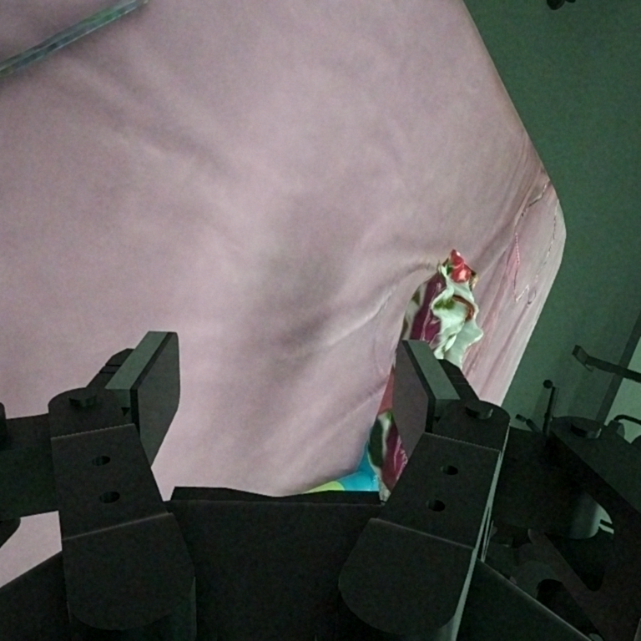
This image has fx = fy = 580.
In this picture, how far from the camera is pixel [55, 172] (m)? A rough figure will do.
0.21 meters

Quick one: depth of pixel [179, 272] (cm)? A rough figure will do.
27 centimeters

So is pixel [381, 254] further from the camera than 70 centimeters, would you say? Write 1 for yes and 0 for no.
0

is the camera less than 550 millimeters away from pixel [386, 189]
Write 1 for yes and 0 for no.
1

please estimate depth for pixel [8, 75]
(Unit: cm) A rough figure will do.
19 centimeters

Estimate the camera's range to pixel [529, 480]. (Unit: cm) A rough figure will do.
11 centimeters

